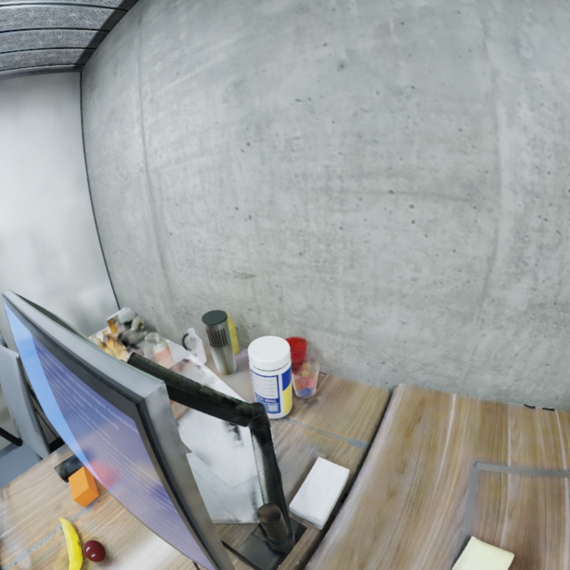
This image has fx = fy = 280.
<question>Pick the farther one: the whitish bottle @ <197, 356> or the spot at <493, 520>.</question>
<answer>whitish bottle @ <197, 356></answer>
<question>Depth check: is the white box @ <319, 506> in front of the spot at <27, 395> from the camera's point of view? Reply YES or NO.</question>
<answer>YES</answer>
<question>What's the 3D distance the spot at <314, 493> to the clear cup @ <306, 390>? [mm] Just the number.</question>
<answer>321</answer>
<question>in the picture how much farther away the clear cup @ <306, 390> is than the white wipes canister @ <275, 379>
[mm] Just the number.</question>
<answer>109</answer>
